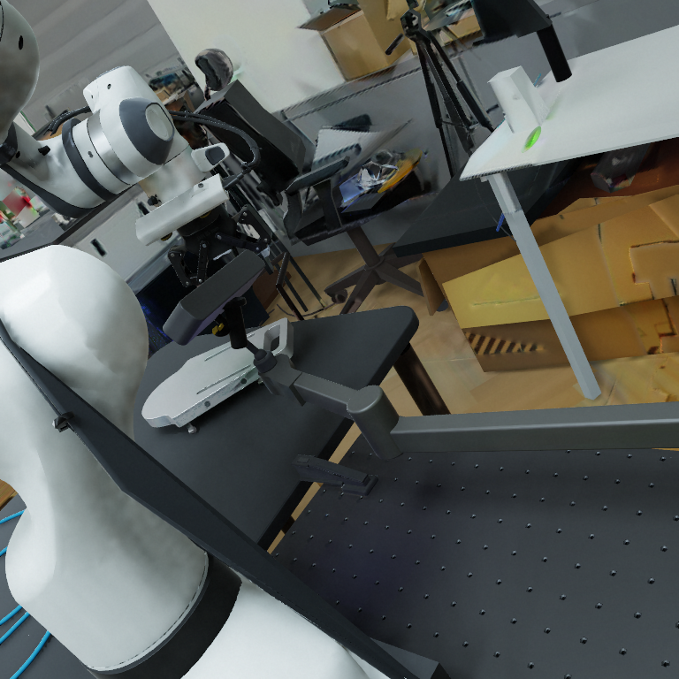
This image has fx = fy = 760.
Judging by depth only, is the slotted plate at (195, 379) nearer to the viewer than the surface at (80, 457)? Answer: no
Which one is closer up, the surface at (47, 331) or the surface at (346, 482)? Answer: the surface at (47, 331)
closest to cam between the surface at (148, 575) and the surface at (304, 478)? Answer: the surface at (148, 575)
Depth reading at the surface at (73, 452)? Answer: 43 centimetres
